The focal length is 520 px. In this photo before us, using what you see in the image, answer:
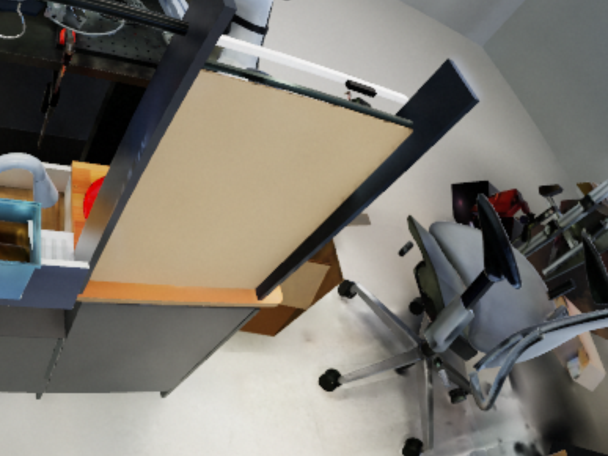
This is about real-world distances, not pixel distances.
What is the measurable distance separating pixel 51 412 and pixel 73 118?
88.3 centimetres

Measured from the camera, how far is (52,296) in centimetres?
73.9

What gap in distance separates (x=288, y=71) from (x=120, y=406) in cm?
196.9

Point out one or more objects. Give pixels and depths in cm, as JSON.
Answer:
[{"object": "grey tap", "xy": [46, 197], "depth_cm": 66.7}]

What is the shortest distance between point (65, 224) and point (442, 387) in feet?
5.203

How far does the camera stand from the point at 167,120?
497 mm

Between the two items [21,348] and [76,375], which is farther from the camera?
[76,375]

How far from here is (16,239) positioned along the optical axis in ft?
2.019

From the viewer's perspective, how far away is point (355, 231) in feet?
7.261

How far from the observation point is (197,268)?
84.8 cm

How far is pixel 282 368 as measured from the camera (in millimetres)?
1607

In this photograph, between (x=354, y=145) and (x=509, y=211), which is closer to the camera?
(x=354, y=145)

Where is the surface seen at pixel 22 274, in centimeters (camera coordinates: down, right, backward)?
(6.0, -35.9, -60.1)

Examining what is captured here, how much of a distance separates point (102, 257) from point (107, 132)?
500mm

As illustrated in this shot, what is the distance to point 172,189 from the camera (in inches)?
25.67

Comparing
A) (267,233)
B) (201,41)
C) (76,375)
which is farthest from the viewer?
(76,375)

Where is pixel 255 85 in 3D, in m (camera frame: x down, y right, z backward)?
(-0.150, -0.051, -0.538)

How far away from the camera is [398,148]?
0.699 metres
